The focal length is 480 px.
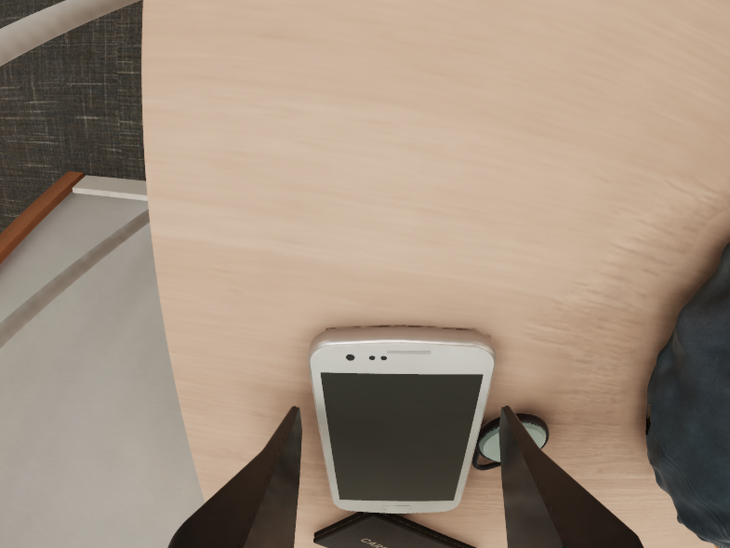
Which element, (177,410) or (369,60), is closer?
(369,60)

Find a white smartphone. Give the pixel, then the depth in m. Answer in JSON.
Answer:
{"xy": [397, 434], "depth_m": 0.190}

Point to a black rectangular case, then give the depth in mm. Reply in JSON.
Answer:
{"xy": [387, 547], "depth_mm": 267}

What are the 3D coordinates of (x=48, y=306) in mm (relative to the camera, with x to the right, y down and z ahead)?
(-452, 40, 589)

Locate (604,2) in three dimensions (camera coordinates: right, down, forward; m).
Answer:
(0.059, -0.070, 0.099)

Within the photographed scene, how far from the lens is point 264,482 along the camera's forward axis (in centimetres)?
13.0

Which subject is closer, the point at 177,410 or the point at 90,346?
the point at 177,410

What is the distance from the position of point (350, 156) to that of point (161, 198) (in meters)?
0.061

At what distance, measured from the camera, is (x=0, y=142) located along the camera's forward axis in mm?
823

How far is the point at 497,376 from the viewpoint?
180 mm

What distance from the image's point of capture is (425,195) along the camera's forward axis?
0.448 ft

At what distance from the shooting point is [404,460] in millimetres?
201

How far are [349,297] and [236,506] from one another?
0.076 meters

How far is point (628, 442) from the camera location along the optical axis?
0.206 m

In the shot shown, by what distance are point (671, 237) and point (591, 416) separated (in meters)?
0.095

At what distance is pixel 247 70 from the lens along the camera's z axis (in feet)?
0.384

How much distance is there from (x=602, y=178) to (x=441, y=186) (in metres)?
0.048

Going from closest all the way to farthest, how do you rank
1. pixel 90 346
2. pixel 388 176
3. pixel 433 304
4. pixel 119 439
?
pixel 388 176 < pixel 433 304 < pixel 119 439 < pixel 90 346

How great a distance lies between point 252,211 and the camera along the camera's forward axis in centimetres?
14.2
